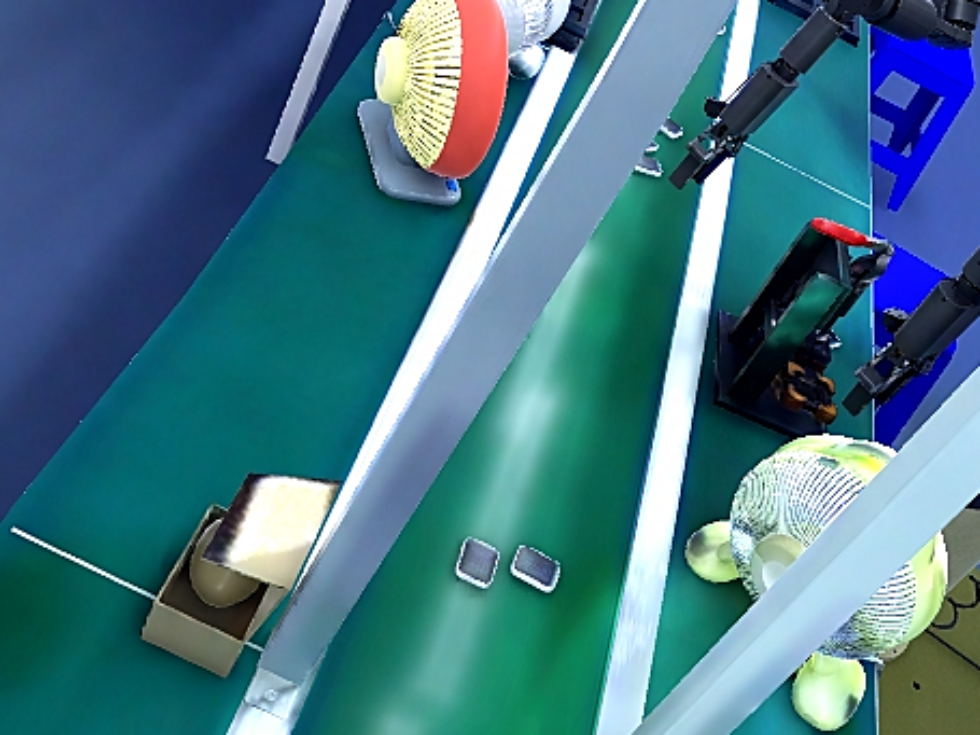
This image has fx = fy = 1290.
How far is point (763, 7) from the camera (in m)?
2.64
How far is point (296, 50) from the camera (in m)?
3.18
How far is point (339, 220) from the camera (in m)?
1.58
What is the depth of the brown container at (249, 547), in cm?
107.6
